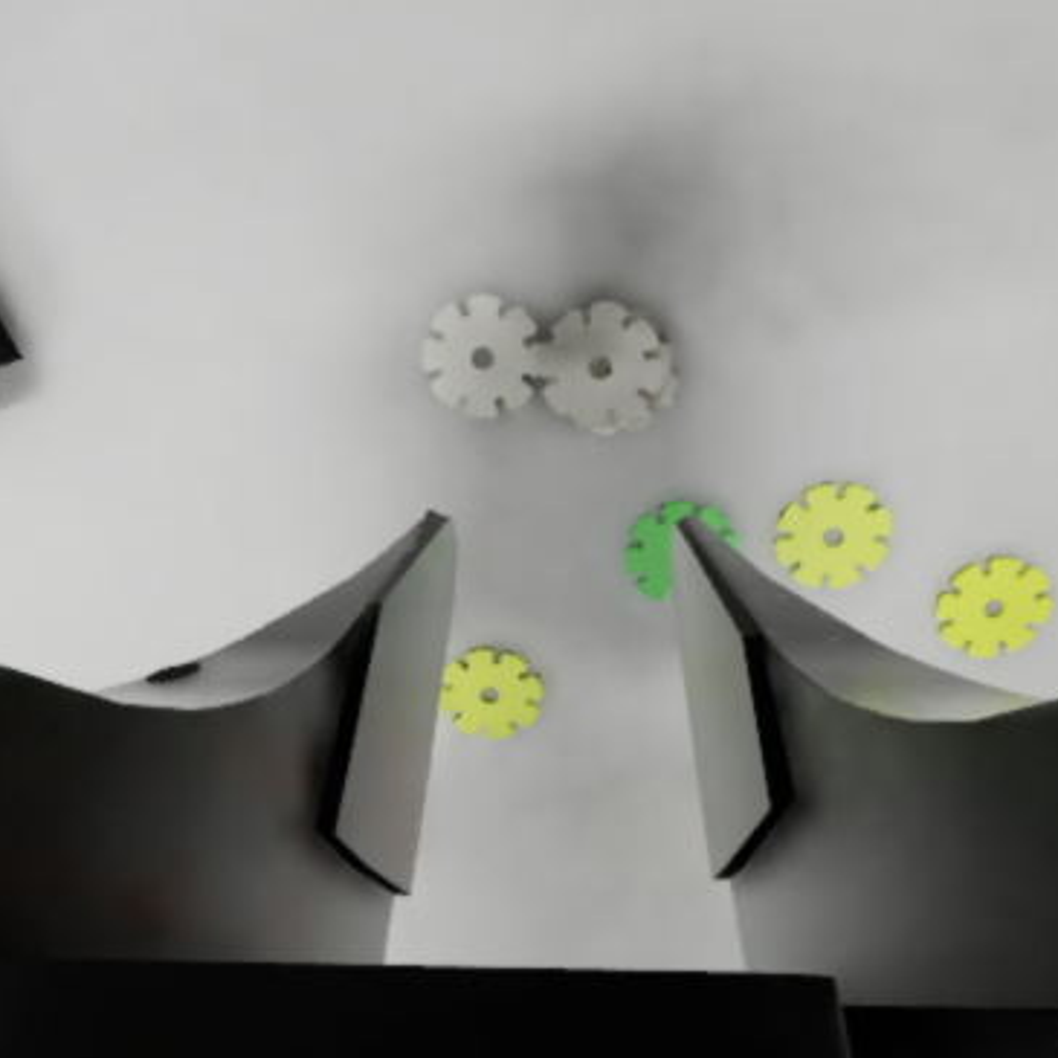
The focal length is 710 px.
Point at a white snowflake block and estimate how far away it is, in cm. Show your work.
Pixel: (511, 349)
Edge pixels: (479, 292), (479, 417)
Apparent size = 417 - 292 = 125 px
True size ≈ 3.2 cm
Distance from the camera = focal length × true size / apparent size = 710 × 3.2 / 125 = 18.2 cm
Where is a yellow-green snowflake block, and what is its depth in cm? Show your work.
Pixel: (975, 595)
Edge pixels: (936, 616), (1051, 597)
Apparent size = √((1051 - 936)² + (616 - 597)²) = 117 px
True size ≈ 3.2 cm
Distance from the camera = focal length × true size / apparent size = 710 × 3.2 / 117 = 19.4 cm
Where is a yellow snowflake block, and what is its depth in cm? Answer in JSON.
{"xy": [818, 497], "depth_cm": 19.6}
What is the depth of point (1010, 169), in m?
0.171
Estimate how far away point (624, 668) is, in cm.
21.7
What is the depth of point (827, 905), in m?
0.071
